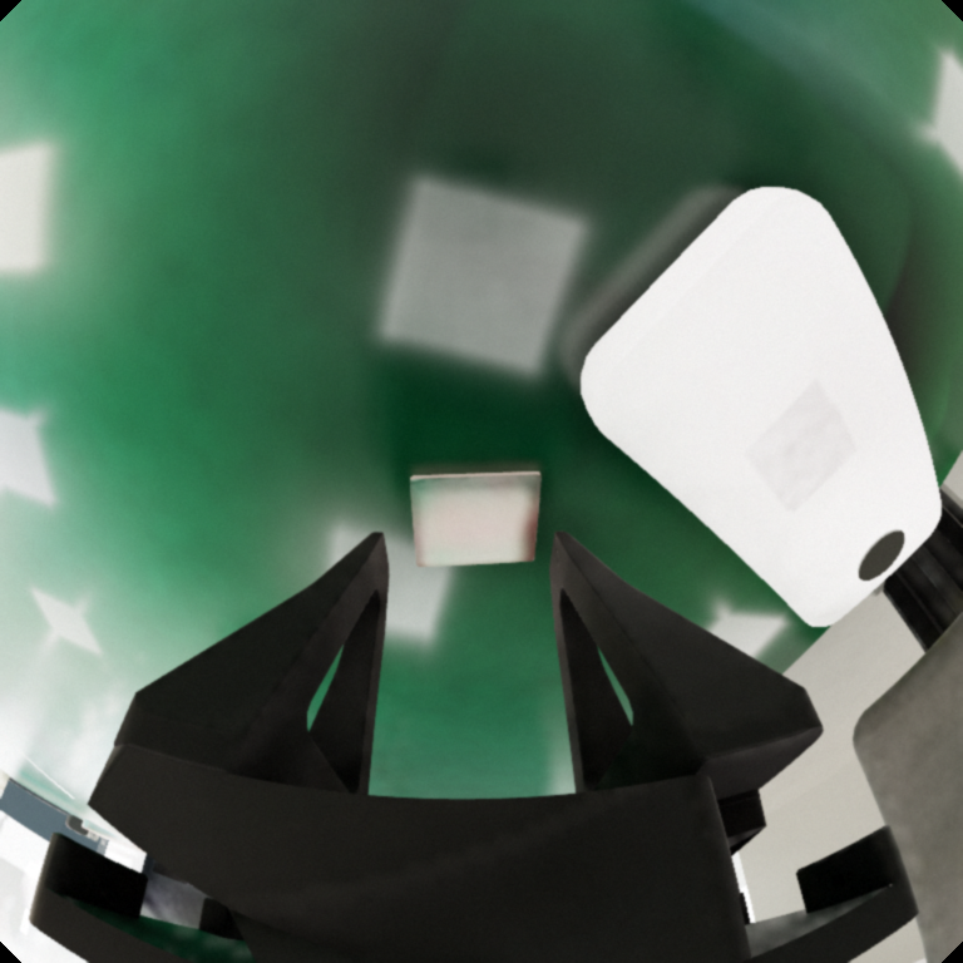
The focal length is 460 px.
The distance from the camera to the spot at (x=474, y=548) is 134 millimetres.
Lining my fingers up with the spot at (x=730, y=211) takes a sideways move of 56 millimetres right.
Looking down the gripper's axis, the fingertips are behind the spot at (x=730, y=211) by 6 millimetres.
